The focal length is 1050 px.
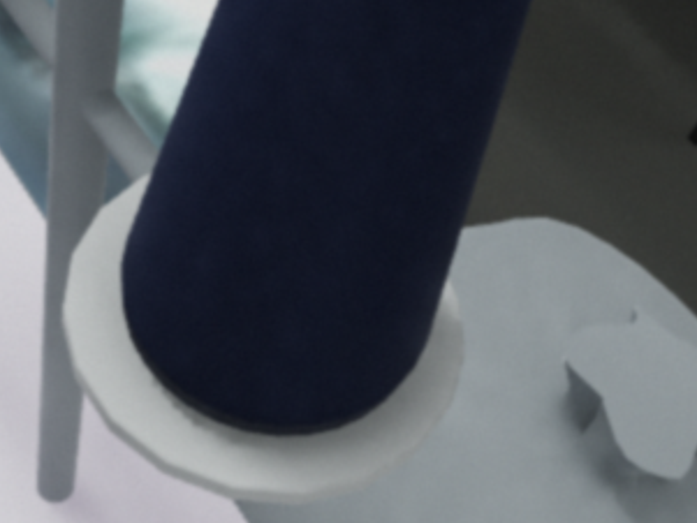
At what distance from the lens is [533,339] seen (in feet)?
2.258

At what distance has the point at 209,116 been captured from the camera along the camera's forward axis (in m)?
0.169

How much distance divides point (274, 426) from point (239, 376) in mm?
17

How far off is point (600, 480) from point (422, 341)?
1.426 feet

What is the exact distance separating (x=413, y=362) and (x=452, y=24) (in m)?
0.091

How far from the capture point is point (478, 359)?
2.191ft

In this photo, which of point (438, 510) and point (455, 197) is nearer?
point (455, 197)

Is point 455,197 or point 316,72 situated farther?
point 455,197

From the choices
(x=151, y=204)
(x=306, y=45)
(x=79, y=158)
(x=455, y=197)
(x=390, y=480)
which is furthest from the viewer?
(x=390, y=480)

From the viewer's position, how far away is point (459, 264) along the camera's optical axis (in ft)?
2.423

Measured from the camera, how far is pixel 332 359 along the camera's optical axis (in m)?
0.194

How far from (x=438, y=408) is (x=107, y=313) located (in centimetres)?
7.4

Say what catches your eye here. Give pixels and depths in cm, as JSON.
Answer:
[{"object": "thread stand", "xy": [82, 89], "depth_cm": 26.4}]

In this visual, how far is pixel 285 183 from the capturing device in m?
0.164

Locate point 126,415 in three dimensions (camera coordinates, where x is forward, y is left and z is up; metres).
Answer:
(0.209, 0.044, -0.030)

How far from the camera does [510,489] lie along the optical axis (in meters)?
0.618

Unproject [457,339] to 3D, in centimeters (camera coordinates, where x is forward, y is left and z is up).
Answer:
(24.0, -2.5, -1.8)

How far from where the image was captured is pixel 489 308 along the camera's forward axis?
704 millimetres
